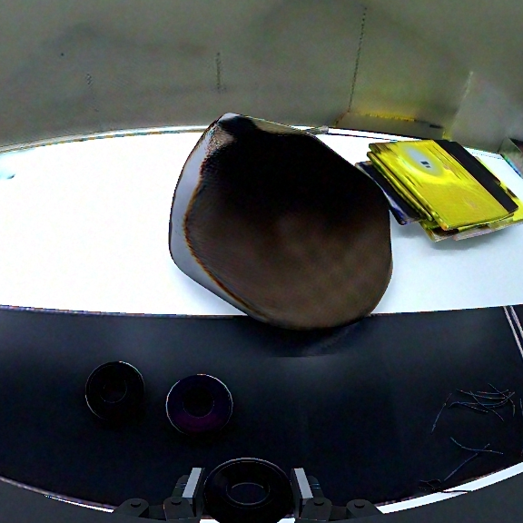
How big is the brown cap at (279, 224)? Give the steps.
Physical size ≈ 22.4 cm
Opposite edges: (184, 162), (384, 293)
Size in pixels = √((384 − 184)² + (293 − 162)²) = 239 px
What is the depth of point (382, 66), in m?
0.46
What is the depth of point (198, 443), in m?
0.23
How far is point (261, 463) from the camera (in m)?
0.17
